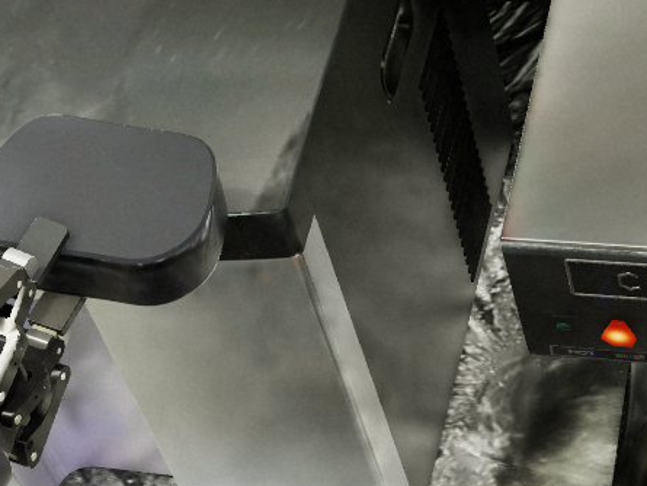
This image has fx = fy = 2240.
I need the actual distance from the spot at (179, 239) to the spot at (630, 226), not the on-screen one.
A) 0.5 feet
B) 0.8 feet
C) 0.3 feet
B) 0.8 feet
As seen in the photo, which lies farther from the camera: the spot at (585, 175) or the spot at (527, 354)?
A) the spot at (527, 354)
B) the spot at (585, 175)
A) the spot at (527, 354)
Taking 8 feet as the threshold, is the spot at (535, 467) beyond it from the camera?
A) No
B) Yes
A) No
How far into the scene is the spot at (133, 165), counting from the camera?
A) 38.2 feet
B) 18.0 feet
C) 4.0 feet
D) 8.5 feet
C) 4.0 feet
distance camera the spot at (588, 384)
A) 5.4 feet
B) 8.1 feet
A) 5.4 feet
Say the depth of the spot at (179, 239).
A) 6.8 feet
B) 3.9 feet
B) 3.9 feet
Using depth, how far is the spot at (585, 175) from the spot at (527, 354)?
A) 0.5 feet
B) 1.6 feet
C) 0.9 feet
D) 0.3 feet
B) 1.6 feet
